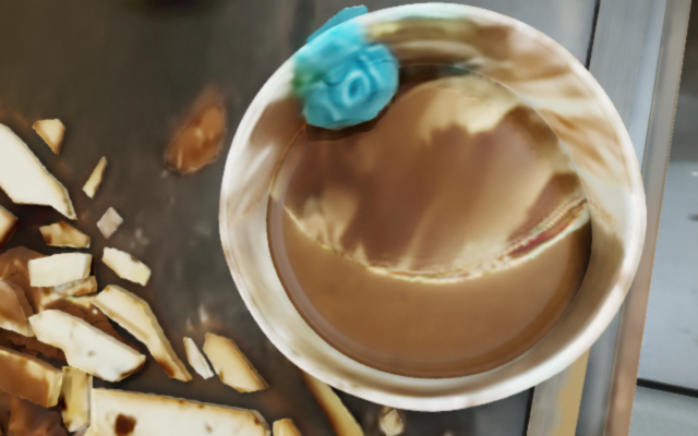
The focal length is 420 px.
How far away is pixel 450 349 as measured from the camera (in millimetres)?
192

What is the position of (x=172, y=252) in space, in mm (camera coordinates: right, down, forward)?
(-138, 27, 332)

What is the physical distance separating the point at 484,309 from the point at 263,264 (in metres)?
0.11

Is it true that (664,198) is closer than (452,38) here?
No

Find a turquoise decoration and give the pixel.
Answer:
(351,105)

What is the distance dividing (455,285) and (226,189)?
0.12 metres

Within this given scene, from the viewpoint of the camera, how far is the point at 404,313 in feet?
0.66

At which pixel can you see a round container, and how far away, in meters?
(454, 196), 0.203 meters

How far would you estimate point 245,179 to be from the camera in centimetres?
20.7

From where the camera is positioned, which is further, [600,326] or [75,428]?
[75,428]

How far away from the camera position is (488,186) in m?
0.20

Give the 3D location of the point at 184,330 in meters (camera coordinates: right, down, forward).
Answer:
(-0.123, 0.085, 0.317)

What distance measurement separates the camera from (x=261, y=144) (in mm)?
212

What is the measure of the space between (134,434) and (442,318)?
246 mm

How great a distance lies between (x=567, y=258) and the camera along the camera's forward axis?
18.5 cm

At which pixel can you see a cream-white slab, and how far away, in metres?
[67, 334], 0.317 metres

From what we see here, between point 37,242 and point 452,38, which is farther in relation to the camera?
point 37,242

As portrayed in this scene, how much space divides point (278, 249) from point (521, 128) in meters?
0.13

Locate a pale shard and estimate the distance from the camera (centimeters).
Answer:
(25, 180), 37.5 centimeters

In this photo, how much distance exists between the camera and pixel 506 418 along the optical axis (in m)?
0.25

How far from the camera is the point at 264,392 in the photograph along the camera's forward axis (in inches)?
11.54
